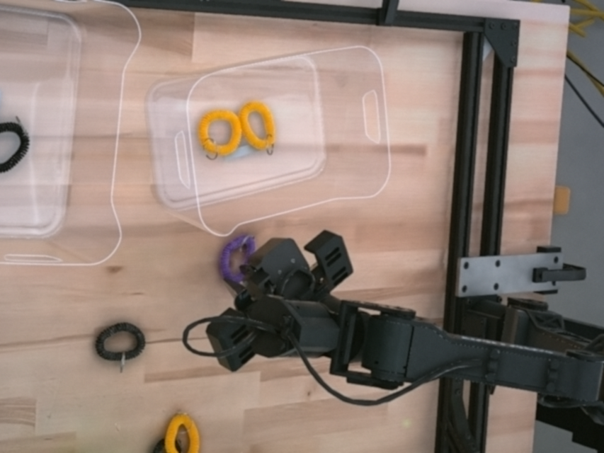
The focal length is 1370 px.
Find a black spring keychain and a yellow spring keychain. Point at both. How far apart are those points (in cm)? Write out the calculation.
Black spring keychain: at (118, 354), depth ≈ 148.7 cm
Yellow spring keychain: at (223, 150), depth ≈ 152.2 cm
Difference in the image plane ≈ 25.0 cm
Depth difference = 152.2 - 148.7 = 3.5 cm
Total distance = sqrt(difference in the image plane^2 + depth difference^2) = sqrt(25.0^2 + 3.5^2) = 25.2 cm
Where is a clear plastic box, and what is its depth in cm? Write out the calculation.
Location: (231, 192)
Opposite edges: (150, 164), (387, 120)
Span in the image = sqrt((387 - 150)^2 + (164 - 120)^2) = 241 px
Real span ≈ 27.3 cm
Depth = focal length * real span / span in the image = 1370 * 27.3 / 241 = 155.2 cm
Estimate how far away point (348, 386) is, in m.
1.687
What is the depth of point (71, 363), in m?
1.467
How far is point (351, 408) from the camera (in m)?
1.695
